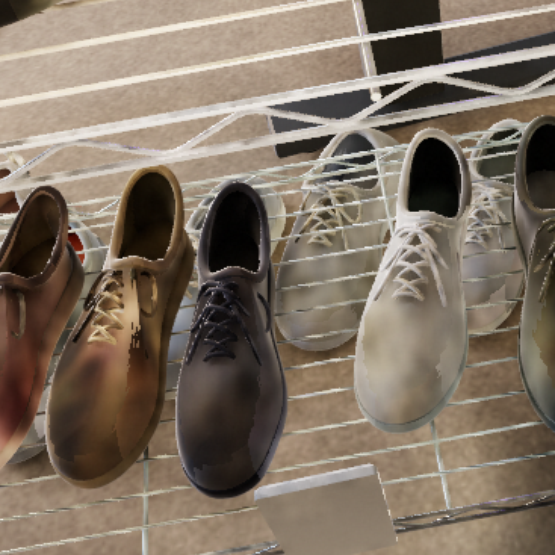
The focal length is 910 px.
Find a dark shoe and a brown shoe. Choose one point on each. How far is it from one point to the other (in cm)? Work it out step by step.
Dark shoe: at (236, 316), depth ≈ 71.9 cm
Brown shoe: at (23, 324), depth ≈ 75.4 cm
Difference across the image ≈ 18.3 cm
Depth difference = 75.4 - 71.9 = 3.5 cm
Distance = √(difference across the image² + depth difference²) = √(18.3² + 3.5²) = 18.6 cm
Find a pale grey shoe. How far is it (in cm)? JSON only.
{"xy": [406, 306], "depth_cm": 73.2}
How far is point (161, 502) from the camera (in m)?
0.893
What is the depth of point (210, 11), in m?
1.361
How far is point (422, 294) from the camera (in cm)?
73.2
